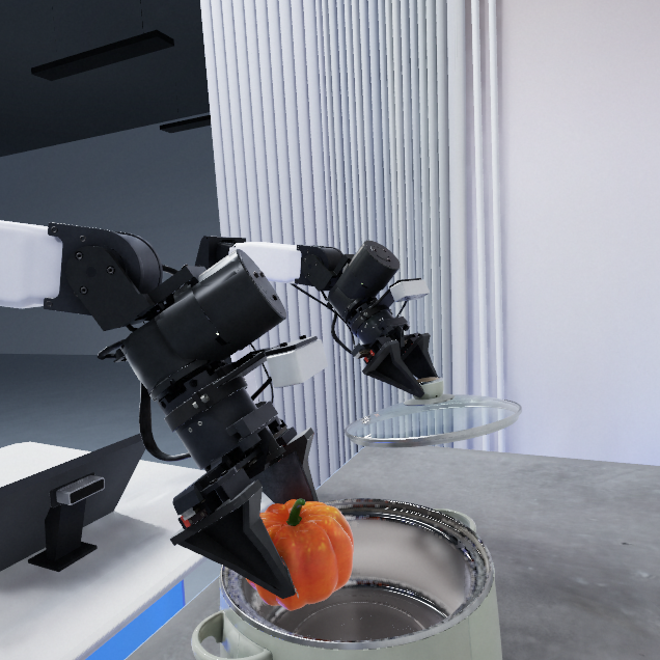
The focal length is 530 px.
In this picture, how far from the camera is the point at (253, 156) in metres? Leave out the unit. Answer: 2.0
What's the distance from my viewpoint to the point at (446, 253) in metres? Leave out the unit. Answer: 1.8
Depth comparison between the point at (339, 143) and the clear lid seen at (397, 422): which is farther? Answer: point at (339, 143)
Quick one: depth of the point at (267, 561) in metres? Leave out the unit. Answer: 0.3
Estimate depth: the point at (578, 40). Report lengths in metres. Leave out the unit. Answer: 1.6
